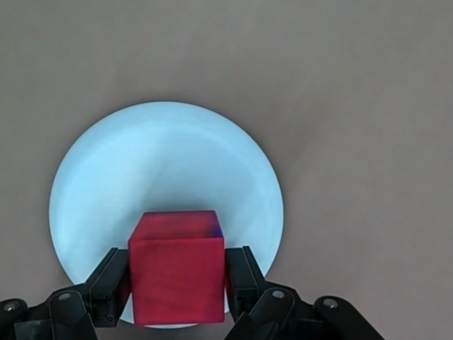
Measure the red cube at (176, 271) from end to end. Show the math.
True span ≈ 6.6 cm
Edges: (174, 210), (178, 324)
Span in the image = √((178 − 174)² + (324 − 210)²) = 114 px
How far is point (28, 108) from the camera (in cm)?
20.3
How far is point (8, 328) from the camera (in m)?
0.10
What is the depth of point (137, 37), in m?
0.20
